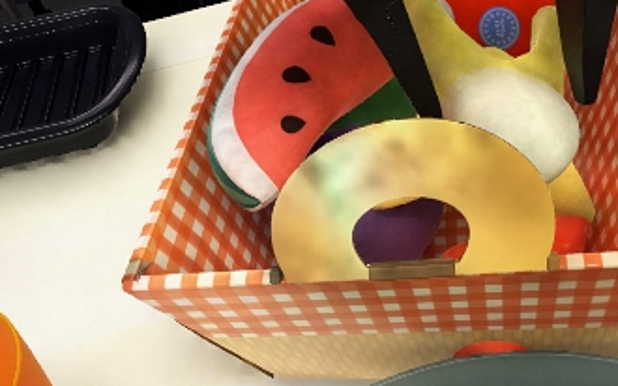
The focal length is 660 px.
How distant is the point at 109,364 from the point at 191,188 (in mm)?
115

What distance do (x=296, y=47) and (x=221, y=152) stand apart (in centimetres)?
5.4

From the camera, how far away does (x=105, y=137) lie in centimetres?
43.8

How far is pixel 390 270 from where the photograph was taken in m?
0.186

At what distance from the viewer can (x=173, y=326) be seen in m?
0.320

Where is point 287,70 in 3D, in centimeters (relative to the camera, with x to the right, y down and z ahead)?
(-0.7, -4.6, 25.4)

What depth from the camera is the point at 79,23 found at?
51.2 centimetres

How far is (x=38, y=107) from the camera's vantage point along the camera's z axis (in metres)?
0.481

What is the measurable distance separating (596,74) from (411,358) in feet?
0.403

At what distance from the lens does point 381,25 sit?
196mm

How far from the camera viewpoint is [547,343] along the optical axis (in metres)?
0.223

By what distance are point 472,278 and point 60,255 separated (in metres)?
0.259

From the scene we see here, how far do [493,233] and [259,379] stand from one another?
0.150 metres

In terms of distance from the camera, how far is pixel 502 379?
0.229m

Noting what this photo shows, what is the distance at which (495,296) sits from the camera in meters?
0.194

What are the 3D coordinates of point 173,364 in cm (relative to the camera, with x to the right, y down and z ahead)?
(-6.0, 7.7, 30.5)

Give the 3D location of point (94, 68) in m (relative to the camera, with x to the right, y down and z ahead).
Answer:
(-0.151, -0.089, 0.505)
